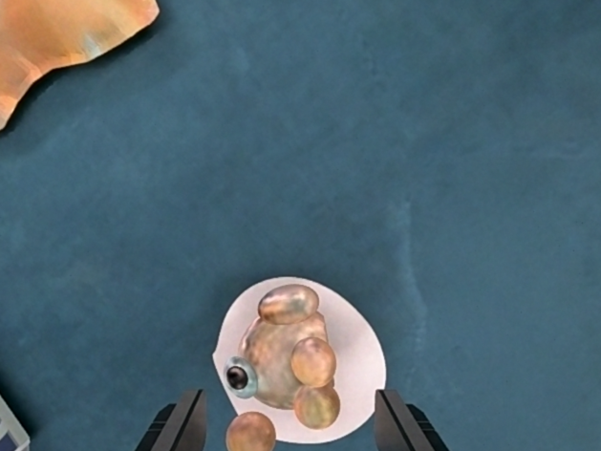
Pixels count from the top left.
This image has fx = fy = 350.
From this vantage point, how far off is the surface at [353, 17]? A rough figure will do.
Answer: 21 cm
Camera distance of the surface at [420, 163]? A rough figure will do.
Answer: 21 cm
From this vantage point, how far off is the surface at [276, 133]? A rough figure will do.
Answer: 22 cm
Less than 53 cm between the lens and the surface at [244, 263]? (Y/N)
Answer: Y
